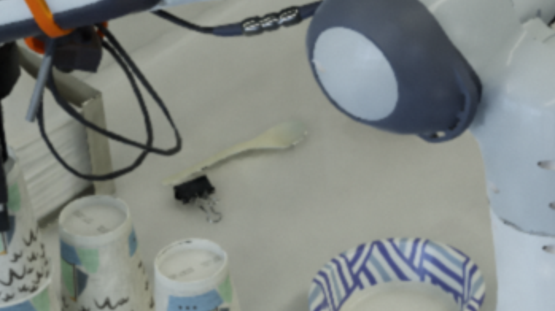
distance from camera to the purple patterned paper dish at [361, 305]: 2.70 m.
distance from camera to the spot at pixel [7, 284]: 2.51 m.
distance from camera to the spot at pixel [476, 103]: 1.99 m.
distance from camera to the spot at pixel [46, 107]: 2.83 m.
